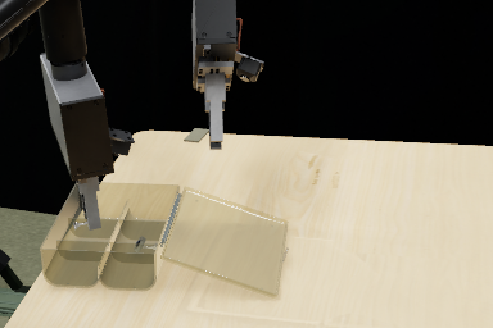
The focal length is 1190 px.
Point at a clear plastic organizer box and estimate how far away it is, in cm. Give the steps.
Position in the image: (185, 219)
Endpoints: (48, 232), (284, 244)
Size in pixels = sqrt((284 - 48)^2 + (244 - 232)^2) = 236 px
True size: about 25.7 cm
Depth = focal length * true size / size in pixels = 1190 * 25.7 / 236 = 129.6 cm
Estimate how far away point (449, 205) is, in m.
1.38
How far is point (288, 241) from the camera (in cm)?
131.3
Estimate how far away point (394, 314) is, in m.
1.16
